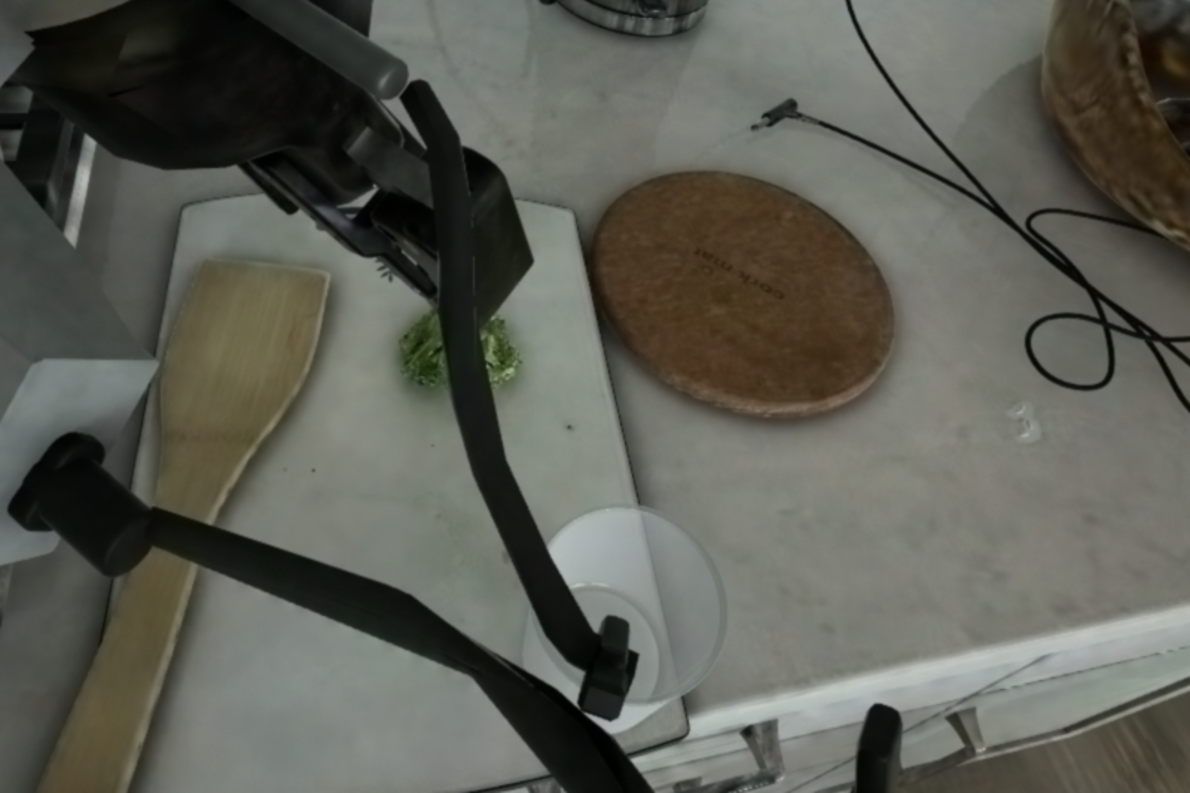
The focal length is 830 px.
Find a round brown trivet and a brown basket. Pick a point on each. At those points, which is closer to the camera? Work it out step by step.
Round brown trivet: at (815, 310), depth ≈ 47.9 cm
Brown basket: at (1120, 51), depth ≈ 57.4 cm
Compare the depths: 47.9 < 57.4
Answer: round brown trivet
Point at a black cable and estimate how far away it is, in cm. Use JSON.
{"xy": [1095, 295], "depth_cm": 54.0}
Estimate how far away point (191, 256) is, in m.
0.421
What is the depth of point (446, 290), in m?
0.125
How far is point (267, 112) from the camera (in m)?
0.172
